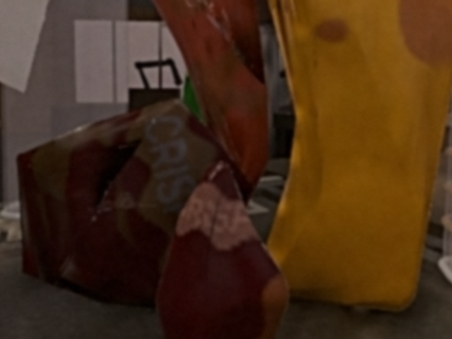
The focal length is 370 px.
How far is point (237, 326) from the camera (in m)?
0.085
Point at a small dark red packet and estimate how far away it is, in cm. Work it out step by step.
Pixel: (227, 313)
Edges: (161, 273), (285, 311)
Apparent span = sqrt((285 - 161)^2 + (311 - 273)^2) = 130 px
True span: about 3.1 cm
Distance = focal length * true span / apparent span = 370 * 3.1 / 130 = 8.8 cm
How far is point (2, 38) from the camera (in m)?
0.196
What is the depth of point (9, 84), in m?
0.196
